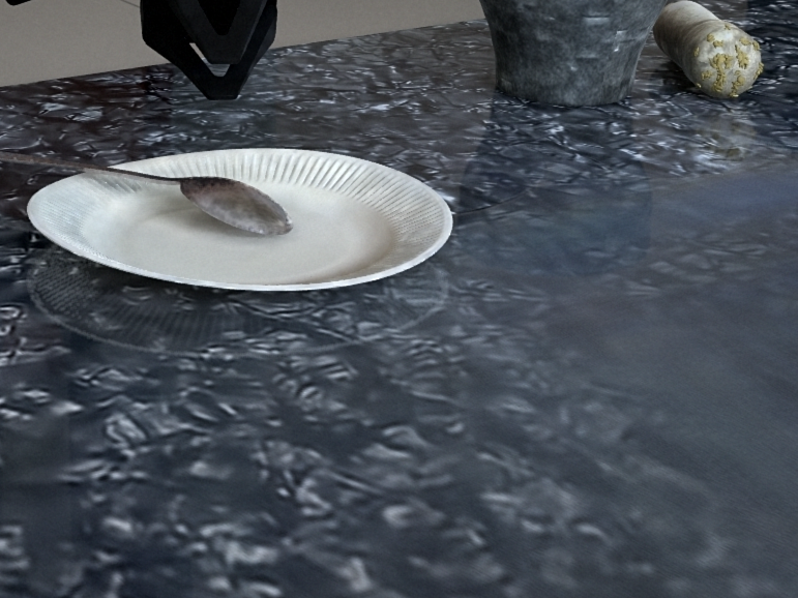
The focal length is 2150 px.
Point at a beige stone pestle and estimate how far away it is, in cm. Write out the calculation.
Position in the image: (700, 35)
Edges: (688, 77), (725, 21)
Size in the image = √((725 - 688)² + (77 - 21)²) = 67 px
Real size ≈ 3.7 cm
Depth = focal length × real size / size in the image = 2150 × 3.7 / 67 = 118.7 cm
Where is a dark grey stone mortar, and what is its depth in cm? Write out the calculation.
Position in the image: (557, 24)
Edges: (481, 7), (664, 7)
Size in the image = 664 - 481 = 183 px
Real size ≈ 9.8 cm
Depth = focal length × real size / size in the image = 2150 × 9.8 / 183 = 115.1 cm
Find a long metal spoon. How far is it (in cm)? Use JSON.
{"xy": [235, 211], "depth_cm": 93.6}
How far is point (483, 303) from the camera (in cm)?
87.9
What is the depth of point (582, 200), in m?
1.01
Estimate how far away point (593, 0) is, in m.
1.13
